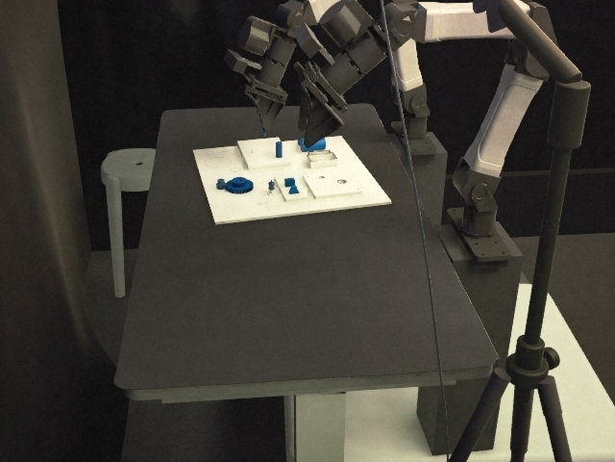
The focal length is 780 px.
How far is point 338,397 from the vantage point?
1.224m

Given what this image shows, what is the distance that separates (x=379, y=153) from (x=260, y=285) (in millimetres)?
649

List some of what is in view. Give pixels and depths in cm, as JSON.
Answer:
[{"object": "stool", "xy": [125, 171], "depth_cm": 272.6}, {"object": "white task board", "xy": [332, 166], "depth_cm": 184.0}, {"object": "light stand", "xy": [522, 363], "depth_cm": 103.0}]

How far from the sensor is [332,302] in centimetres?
136.1

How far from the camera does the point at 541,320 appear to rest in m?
1.007

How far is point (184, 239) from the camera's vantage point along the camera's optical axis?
1556 mm

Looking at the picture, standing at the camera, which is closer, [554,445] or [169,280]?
[554,445]

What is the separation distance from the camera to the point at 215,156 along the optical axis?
189.6 centimetres

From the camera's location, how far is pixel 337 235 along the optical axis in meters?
1.570

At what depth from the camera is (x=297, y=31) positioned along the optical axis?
1.337 meters

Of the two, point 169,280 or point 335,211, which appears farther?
point 335,211

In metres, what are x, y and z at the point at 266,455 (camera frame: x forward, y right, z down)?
(2.185, -0.114, 0.627)

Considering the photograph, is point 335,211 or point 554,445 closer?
point 554,445

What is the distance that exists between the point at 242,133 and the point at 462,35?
2.768 ft

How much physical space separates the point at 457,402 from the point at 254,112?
0.985m

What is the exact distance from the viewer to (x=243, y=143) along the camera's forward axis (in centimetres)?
192.9

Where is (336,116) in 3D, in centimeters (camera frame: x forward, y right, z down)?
(132.2, 5.0, -19.3)

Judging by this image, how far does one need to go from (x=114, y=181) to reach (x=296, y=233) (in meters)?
1.284
